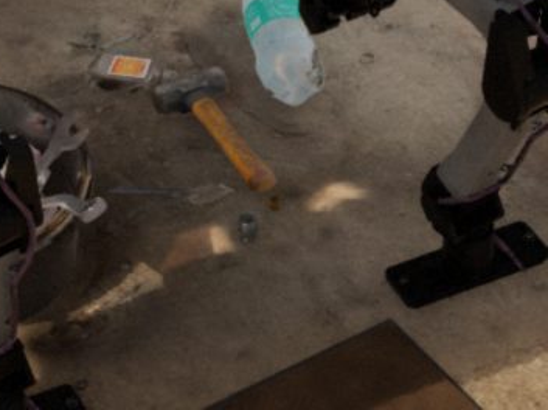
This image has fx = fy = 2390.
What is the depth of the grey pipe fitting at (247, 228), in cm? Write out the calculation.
Real size ≈ 3.7 cm
Edges: (247, 214), (247, 243)
Size in the image = 243 - 214 = 29 px
Distance from the camera = focal length · real size / size in the image = 2390 · 3.7 / 29 = 304.9 cm
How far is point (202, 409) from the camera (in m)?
2.81
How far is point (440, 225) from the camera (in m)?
2.90
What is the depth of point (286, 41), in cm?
323.8
